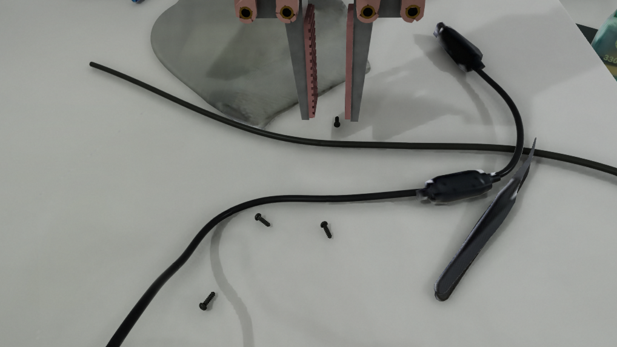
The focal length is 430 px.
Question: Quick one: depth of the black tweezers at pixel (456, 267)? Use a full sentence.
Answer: In camera coordinates, the black tweezers at pixel (456, 267) have a depth of 0.196m.

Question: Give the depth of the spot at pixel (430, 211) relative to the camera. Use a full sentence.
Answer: From where the picture was taken, the spot at pixel (430, 211) is about 0.222m away.

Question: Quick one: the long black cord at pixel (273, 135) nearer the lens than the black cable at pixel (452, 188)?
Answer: Nope.

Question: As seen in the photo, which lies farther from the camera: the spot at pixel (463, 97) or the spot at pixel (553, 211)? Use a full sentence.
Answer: Between the spot at pixel (463, 97) and the spot at pixel (553, 211), the one lying at greater depth is the spot at pixel (463, 97).

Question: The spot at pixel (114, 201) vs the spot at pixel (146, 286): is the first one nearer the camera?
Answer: Nope.

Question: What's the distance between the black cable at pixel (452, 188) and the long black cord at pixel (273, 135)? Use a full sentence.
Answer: The distance separating the black cable at pixel (452, 188) and the long black cord at pixel (273, 135) is roughly 0.107m.

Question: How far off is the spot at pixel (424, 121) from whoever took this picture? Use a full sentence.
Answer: The distance from the camera to the spot at pixel (424, 121) is 0.268m.

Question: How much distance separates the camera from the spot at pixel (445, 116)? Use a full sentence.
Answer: The camera sees the spot at pixel (445, 116) at a depth of 0.270m.

